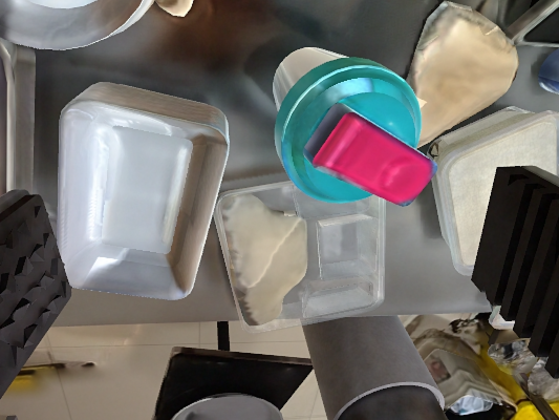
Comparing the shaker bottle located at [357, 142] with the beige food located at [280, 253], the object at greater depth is the beige food.
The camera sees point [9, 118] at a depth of 0.195 metres.
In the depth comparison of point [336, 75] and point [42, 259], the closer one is point [42, 259].
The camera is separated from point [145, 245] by 0.346 metres.
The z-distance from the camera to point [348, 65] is 0.224 metres.
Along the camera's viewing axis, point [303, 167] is 0.237 metres out.
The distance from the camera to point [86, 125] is 0.269 metres.
